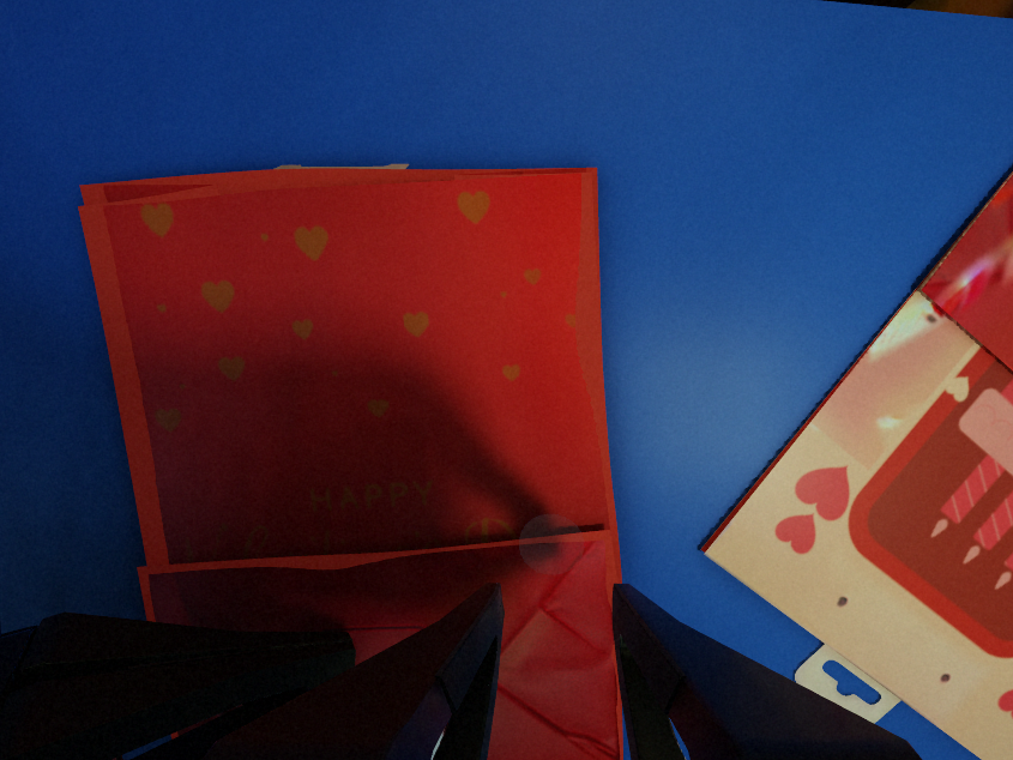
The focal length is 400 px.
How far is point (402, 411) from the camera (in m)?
0.150
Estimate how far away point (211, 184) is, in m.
0.137
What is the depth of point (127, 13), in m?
0.133
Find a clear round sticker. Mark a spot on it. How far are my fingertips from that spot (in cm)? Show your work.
Where the fingertips would meet: pixel (557, 604), depth ≈ 11.8 cm
Clear round sticker: pixel (567, 530), depth ≈ 14.3 cm
Forward = object depth − fingertip depth = 14.3 − 11.8 = 2.5 cm
Right of the fingertips ≈ 0.4 cm
Down from the fingertips ≈ -1.2 cm
Distance = √(forward² + right² + down²) = √(2.5² + 0.4² + (-1.2)²) = 2.8 cm
